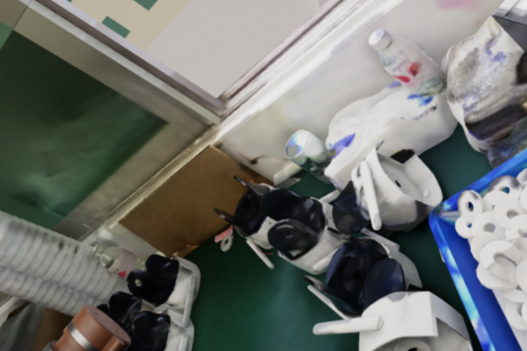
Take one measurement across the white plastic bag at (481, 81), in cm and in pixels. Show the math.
True span ≈ 15.5 cm
Edge pixels: (450, 48), (520, 122)
Span in pixels = √((520 - 450)² + (122 - 48)²) = 102 px
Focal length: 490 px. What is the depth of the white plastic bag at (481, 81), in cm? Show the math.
Distance from the camera = focal length × true span / span in pixels = 490 × 15.5 / 102 = 74.5 cm
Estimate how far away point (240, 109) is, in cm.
99.5
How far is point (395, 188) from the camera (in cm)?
67.0
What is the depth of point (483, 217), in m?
0.587
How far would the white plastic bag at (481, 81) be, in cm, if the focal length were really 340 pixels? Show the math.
Distance from the camera = focal length × true span / span in pixels = 340 × 15.5 / 102 = 51.7 cm
